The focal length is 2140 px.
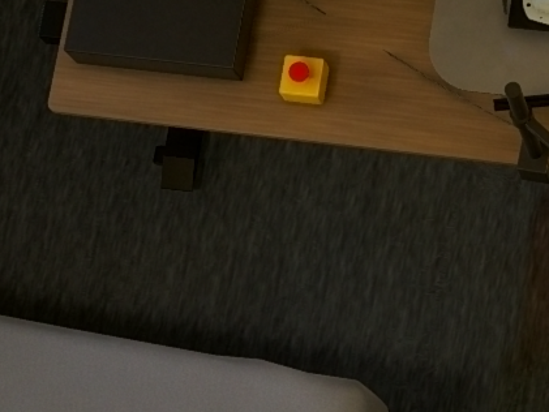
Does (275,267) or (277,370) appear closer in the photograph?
(277,370)

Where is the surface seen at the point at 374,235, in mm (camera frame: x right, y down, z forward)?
(230, 67, 4907)

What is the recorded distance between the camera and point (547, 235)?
4.82 meters

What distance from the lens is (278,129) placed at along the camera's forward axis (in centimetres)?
421.7

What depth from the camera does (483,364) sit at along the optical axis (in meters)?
4.78

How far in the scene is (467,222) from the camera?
15.970 feet

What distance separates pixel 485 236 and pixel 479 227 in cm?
2.6

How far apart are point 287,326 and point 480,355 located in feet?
1.47

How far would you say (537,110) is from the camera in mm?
4116

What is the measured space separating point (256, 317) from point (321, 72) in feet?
3.03

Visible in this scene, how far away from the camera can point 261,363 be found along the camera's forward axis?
14.294ft

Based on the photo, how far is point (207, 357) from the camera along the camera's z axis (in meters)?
4.38

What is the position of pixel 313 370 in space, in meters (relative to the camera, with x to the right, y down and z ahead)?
(0.089, 0.373, 4.862)

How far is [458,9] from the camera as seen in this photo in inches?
164.94

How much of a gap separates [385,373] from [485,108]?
0.91 m

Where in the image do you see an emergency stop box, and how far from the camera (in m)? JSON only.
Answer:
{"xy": [296, 85], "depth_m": 4.166}
